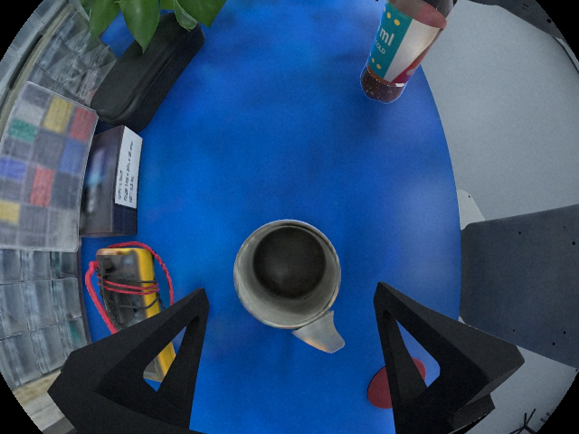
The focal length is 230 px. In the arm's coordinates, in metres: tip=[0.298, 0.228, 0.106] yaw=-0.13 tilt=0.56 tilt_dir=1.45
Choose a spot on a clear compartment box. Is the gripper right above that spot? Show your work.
Clear compartment box: at (51, 183)
Spot straight below the gripper: (292, 268)
Offset right in the image ≈ -0.283 m
Offset up in the image ≈ 0.087 m
Image right, in the arm's axes = (cos(yaw), sin(yaw)) = (cos(-0.13), sin(-0.13)) = (0.992, -0.130)
Image up, in the arm's axes = (-sin(yaw), cos(yaw)) = (0.130, 0.992)
Move = offset right × image right + offset up × image up = -0.283 × (0.992, -0.130) + 0.087 × (0.130, 0.992) = (-0.269, 0.123) m
Target = tip + move = (0.298, 0.228) + (-0.269, 0.123) = (0.029, 0.351) m
Distance to move = √((-0.269)² + 0.123²) = 0.296 m
Lined up (within 0.02 m)? 0.296 ≥ 0.02, so no
